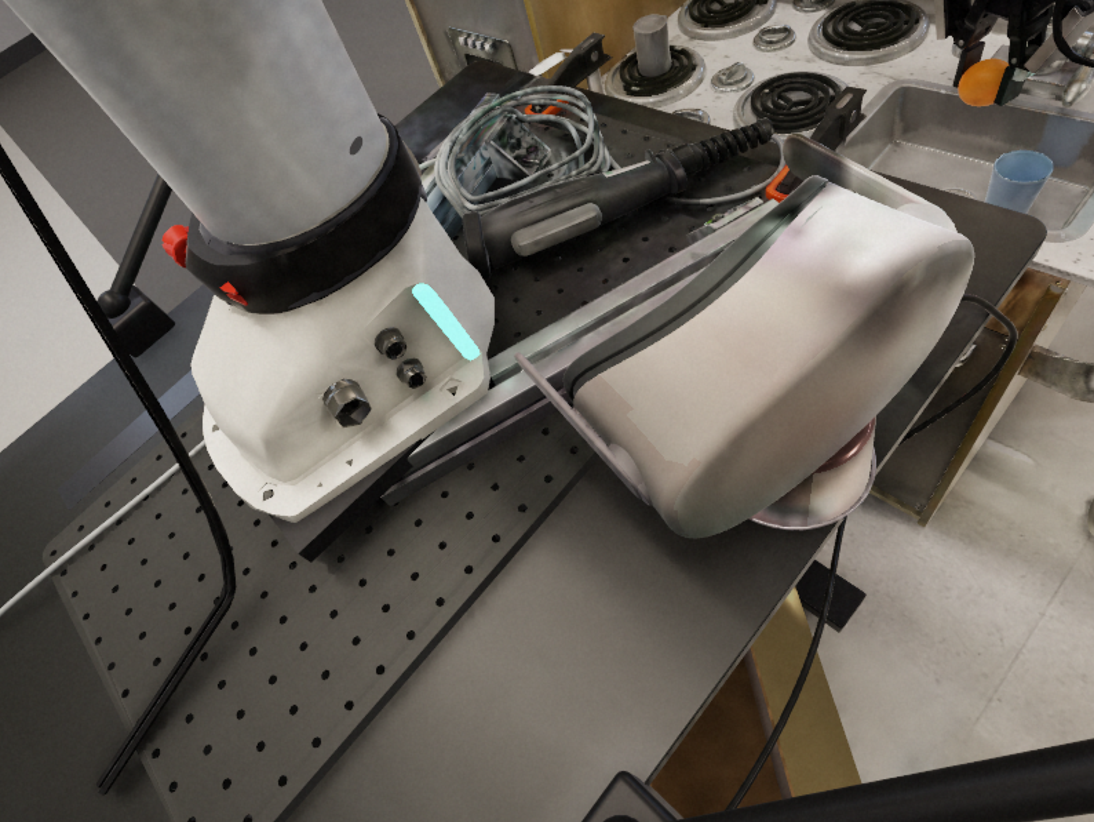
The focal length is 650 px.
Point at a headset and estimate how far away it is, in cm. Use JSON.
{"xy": [838, 305], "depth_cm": 25.3}
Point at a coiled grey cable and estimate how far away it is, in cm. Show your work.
Pixel: (448, 178)
Opposite edges: (435, 176), (596, 119)
Size in pixels = sqrt((596 - 435)^2 + (176 - 119)^2) = 171 px
Actual size ≈ 14.2 cm
Depth = focal length * actual size / size in pixels = 650 * 14.2 / 171 = 54.0 cm
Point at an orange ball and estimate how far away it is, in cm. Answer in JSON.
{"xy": [980, 93], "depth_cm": 59.2}
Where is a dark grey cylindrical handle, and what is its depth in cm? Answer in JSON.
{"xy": [575, 199], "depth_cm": 49.9}
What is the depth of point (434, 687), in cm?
37.6
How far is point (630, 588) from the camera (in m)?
0.377
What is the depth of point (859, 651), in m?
0.932
